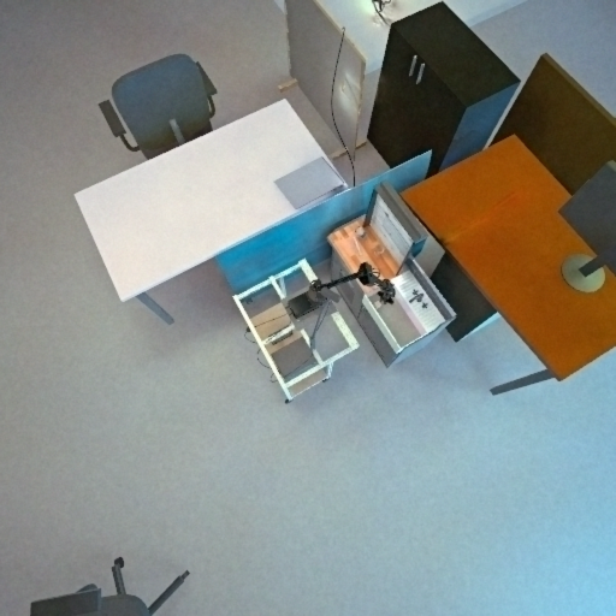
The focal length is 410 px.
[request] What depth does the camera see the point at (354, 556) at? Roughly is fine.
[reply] The point at (354, 556) lies at roughly 2.2 m from the camera.
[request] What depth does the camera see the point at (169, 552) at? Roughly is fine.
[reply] The point at (169, 552) lies at roughly 2.2 m from the camera.
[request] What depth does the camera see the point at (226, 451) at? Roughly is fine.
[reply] The point at (226, 451) lies at roughly 2.4 m from the camera.
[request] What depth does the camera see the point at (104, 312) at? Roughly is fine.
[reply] The point at (104, 312) lies at roughly 2.7 m from the camera.
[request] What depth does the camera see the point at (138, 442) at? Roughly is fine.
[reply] The point at (138, 442) lies at roughly 2.4 m from the camera.
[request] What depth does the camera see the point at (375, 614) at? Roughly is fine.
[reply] The point at (375, 614) lies at roughly 2.1 m from the camera.
